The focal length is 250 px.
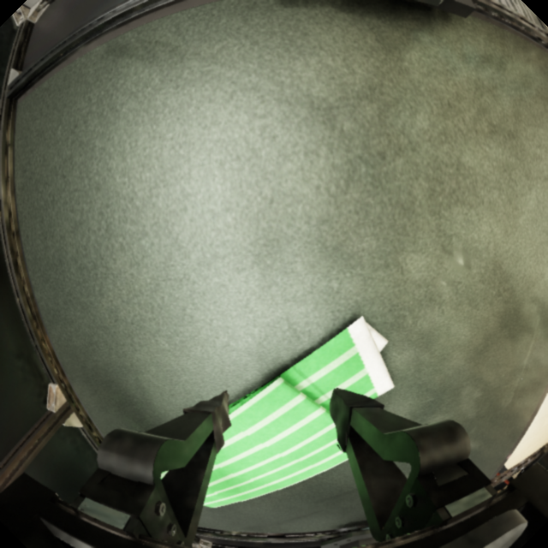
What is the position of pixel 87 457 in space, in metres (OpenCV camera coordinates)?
(-0.282, 0.278, 0.238)

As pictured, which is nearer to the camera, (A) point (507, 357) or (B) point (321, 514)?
(A) point (507, 357)

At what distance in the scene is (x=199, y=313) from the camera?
0.658 ft

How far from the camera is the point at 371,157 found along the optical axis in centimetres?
16.2

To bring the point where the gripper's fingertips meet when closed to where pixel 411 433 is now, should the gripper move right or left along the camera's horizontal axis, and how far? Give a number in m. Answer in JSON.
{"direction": "right", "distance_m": 0.034}

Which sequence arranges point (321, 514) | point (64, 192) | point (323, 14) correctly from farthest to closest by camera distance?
point (321, 514) > point (64, 192) > point (323, 14)

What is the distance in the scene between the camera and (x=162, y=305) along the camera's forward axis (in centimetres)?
20.0

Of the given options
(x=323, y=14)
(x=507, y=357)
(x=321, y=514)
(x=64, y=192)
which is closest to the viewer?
(x=323, y=14)

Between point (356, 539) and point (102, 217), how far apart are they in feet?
2.167

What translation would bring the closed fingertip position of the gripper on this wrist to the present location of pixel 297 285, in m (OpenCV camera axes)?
(0.014, -0.058, 0.067)

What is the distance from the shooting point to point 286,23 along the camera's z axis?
133 millimetres

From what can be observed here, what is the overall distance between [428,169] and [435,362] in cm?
17.8

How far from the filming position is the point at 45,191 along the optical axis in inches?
6.97

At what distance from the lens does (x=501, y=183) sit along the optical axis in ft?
0.512

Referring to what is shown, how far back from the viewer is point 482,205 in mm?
164

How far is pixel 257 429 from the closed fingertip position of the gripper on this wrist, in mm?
121

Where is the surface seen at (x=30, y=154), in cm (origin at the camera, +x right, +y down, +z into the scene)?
(-27.0, -13.2, 16.6)

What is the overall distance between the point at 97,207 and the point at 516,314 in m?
0.437

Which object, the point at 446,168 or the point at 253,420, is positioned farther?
the point at 253,420

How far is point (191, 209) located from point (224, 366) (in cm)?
13.7

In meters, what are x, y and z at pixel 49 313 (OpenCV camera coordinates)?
(-0.265, 0.047, 0.214)

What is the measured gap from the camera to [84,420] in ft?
0.824

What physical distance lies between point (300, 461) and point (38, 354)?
34.8cm

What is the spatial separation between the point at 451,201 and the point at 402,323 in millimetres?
111

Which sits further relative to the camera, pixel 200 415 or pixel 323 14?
pixel 323 14

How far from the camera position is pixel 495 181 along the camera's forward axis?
156mm

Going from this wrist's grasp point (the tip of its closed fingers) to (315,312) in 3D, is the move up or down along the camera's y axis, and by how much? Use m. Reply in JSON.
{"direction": "up", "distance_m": 0.037}
